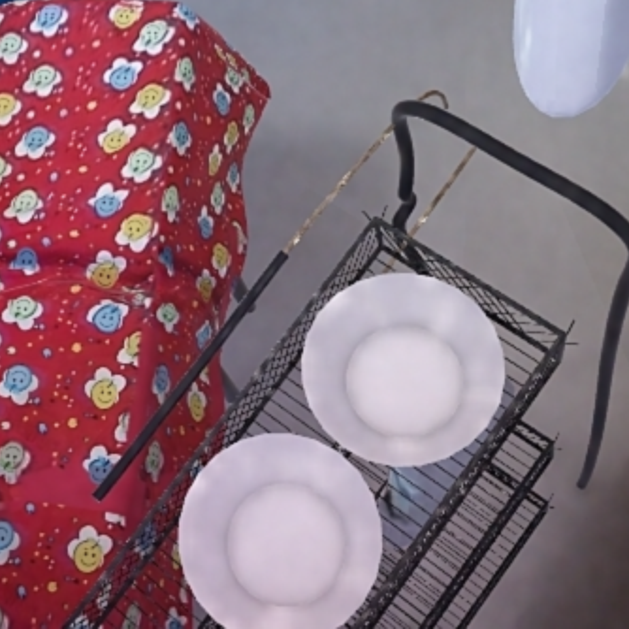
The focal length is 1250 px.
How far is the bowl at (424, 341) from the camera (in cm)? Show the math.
Physical size ~ 16.0 cm
Edges: (301, 370), (504, 370)
Size in pixels = 504 - 301 = 203 px
Distance from the camera = focal length * physical size / size in pixels = 1250 * 16.0 / 203 = 98.5 cm
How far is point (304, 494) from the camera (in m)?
1.013
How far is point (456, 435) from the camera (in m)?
0.975
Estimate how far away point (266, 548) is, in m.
1.003
